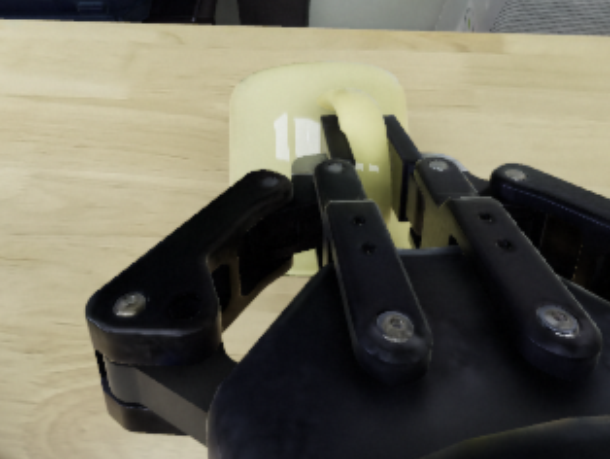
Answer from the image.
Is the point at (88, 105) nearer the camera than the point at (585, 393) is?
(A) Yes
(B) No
B
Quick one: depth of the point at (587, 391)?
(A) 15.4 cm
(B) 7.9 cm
B
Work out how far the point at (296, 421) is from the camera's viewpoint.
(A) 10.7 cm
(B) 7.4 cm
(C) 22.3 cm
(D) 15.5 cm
B
